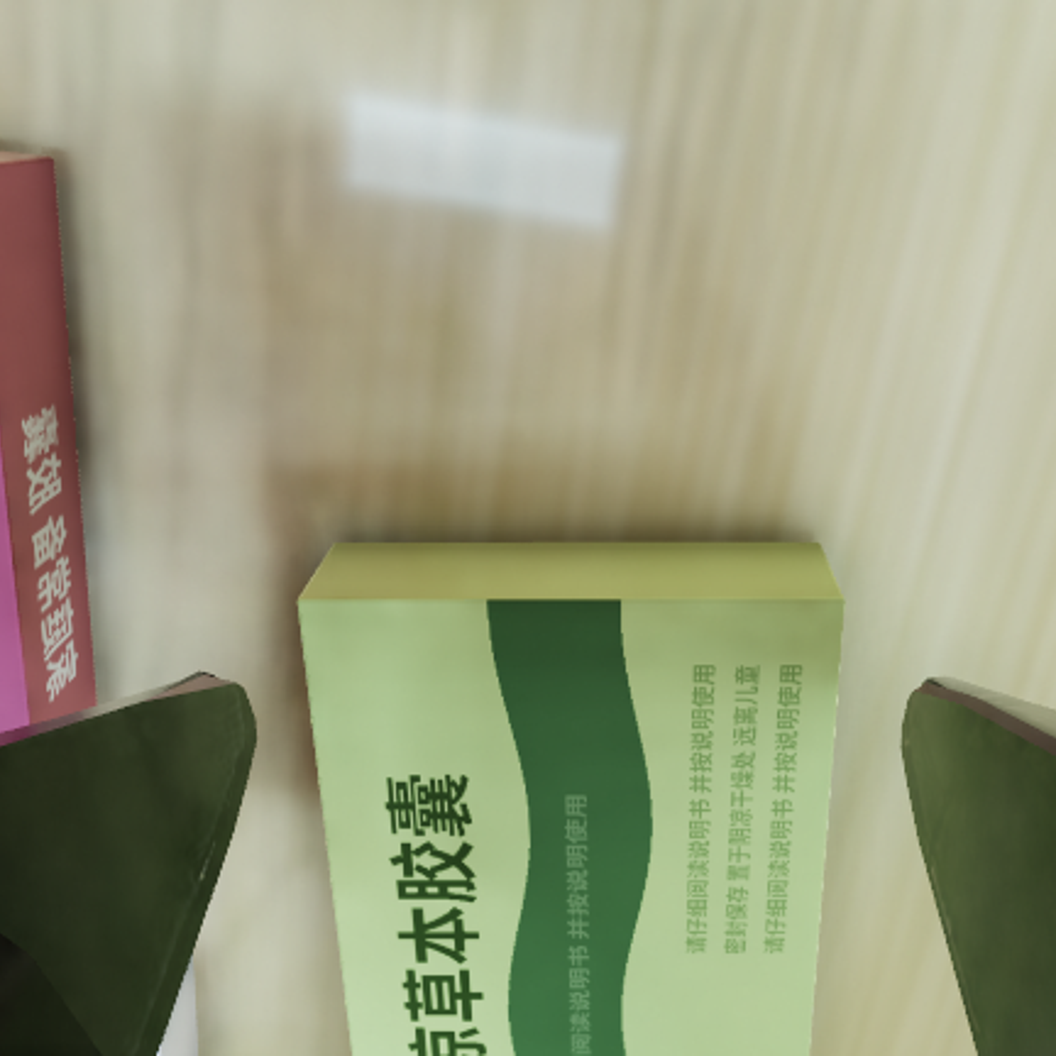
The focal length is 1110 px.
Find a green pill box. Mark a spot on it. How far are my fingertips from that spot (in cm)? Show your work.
Where the fingertips would meet: pixel (568, 670), depth ≈ 13.6 cm
Green pill box: pixel (683, 707), depth ≈ 15.0 cm
Forward = object depth - fingertip depth = 15.0 - 13.6 = 1.4 cm
Right of the fingertips ≈ 1.5 cm
Down from the fingertips ≈ 0.7 cm
Total distance = sqrt(forward^2 + right^2 + down^2) = sqrt(1.4^2 + 1.5^2 + 0.7^2) = 2.2 cm
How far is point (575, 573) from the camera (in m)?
0.152
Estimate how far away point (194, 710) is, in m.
0.123
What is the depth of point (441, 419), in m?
0.156
